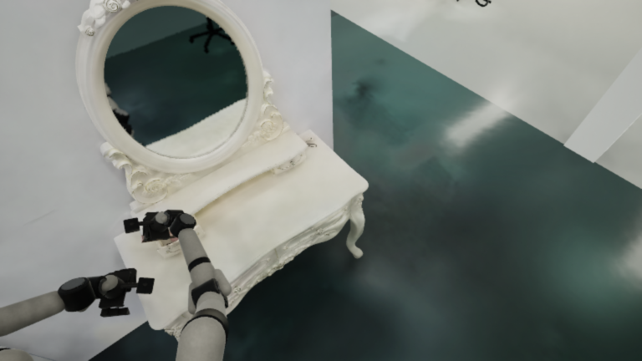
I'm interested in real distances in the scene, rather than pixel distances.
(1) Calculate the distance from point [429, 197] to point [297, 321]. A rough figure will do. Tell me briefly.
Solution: roughly 1.2 metres
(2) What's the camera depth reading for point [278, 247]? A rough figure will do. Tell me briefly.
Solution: That's 1.4 metres.
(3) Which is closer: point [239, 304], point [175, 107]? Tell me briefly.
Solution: Looks like point [175, 107].
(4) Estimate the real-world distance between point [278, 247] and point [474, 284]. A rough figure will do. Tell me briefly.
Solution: My estimate is 1.3 metres.
